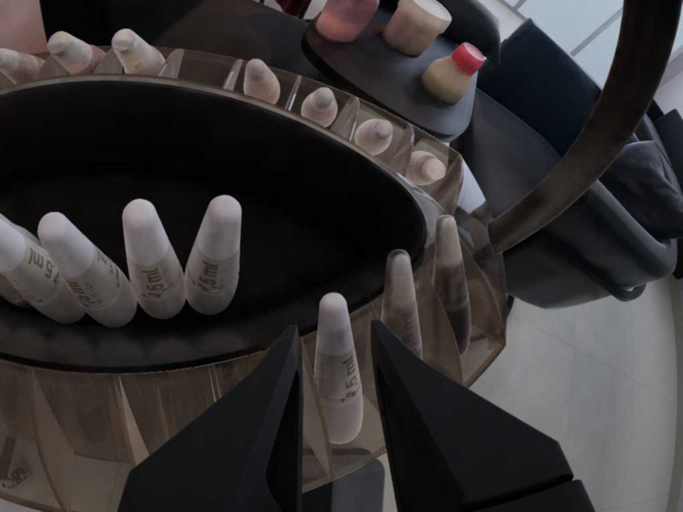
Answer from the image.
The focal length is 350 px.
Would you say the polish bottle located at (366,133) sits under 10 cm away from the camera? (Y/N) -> N
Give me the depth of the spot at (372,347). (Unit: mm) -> 113 mm
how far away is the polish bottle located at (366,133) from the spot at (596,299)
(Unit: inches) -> 30.5 in
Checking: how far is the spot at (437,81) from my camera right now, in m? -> 0.429 m
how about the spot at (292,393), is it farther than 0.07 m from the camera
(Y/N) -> Y
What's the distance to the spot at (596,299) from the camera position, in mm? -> 666 mm
